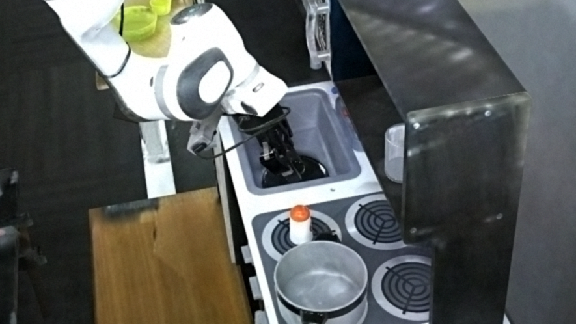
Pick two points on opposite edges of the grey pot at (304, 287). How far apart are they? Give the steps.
Real span ~ 12.5 cm
Edges: (274, 278), (368, 278)
Apparent span = 368 - 274 = 94 px
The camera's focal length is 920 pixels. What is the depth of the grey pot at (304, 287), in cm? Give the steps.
Depth = focal length * real span / apparent span = 920 * 12.5 / 94 = 122.3 cm
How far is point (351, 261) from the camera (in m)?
1.257
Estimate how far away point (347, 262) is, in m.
1.266
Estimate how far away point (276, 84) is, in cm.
139.1
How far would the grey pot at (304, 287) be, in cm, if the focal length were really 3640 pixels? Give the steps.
Depth = focal length * real span / apparent span = 3640 * 12.5 / 94 = 484.0 cm
